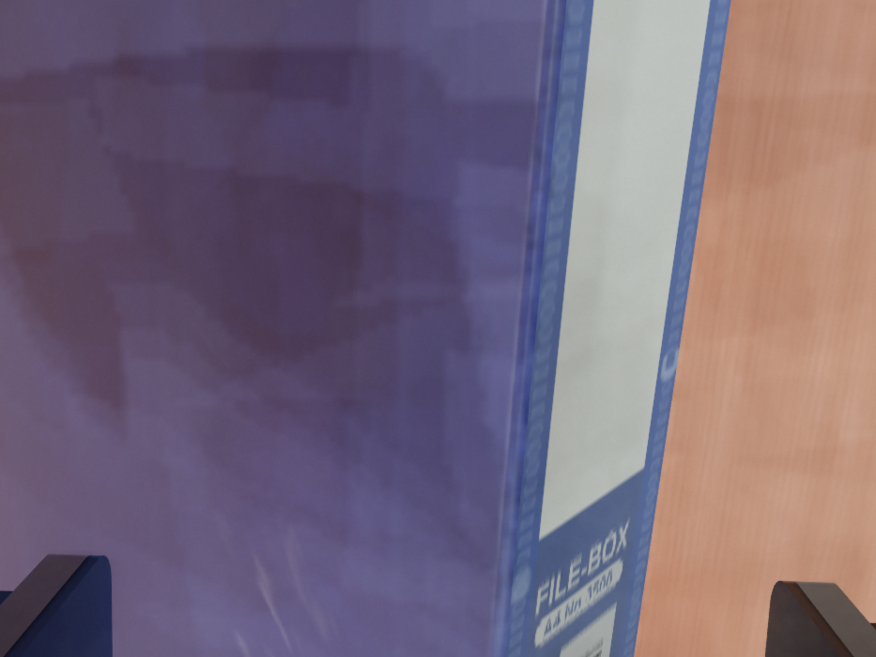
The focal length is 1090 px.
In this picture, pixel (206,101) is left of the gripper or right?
left
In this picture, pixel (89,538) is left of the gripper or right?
left
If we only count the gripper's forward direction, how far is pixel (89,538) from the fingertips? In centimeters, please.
approximately 5.2 cm
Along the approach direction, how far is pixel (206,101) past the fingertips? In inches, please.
approximately 0.3 in
